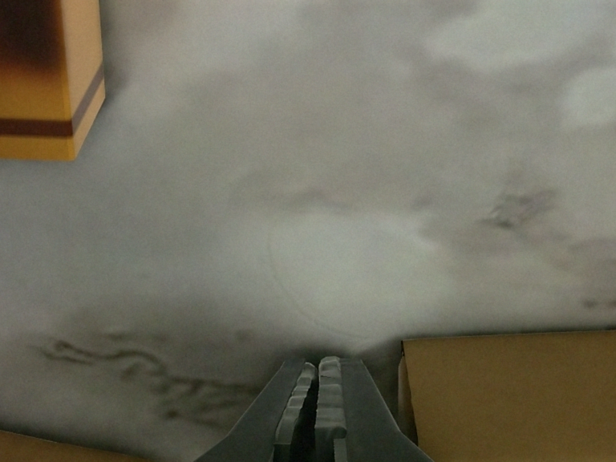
Prompt: Is the camera closer to point [484, 248] than to point [18, 151]?
Response: no

Prompt: Looking at this photo, what's the depth of point [30, 275]? Use a full sentence.
Response: Point [30, 275] has a depth from the camera of 14cm.

Prompt: Could you tell me how far apart point [310, 144] and point [30, 275] really are? Use a full sentence.
Response: The distance of point [310, 144] from point [30, 275] is about 5cm.

Prompt: Can you tell if point [376, 140] is more than 5cm away from the camera?
Response: yes

Prompt: Please report the distance between the lens and point [296, 54]. Use a full sentence.
Response: Point [296, 54] has a depth from the camera of 12cm.

Prompt: Using depth, how far is point [296, 54] from point [18, 151]? Use a full sentence.
Response: Taking depth into account, point [296, 54] and point [18, 151] are 4cm apart.

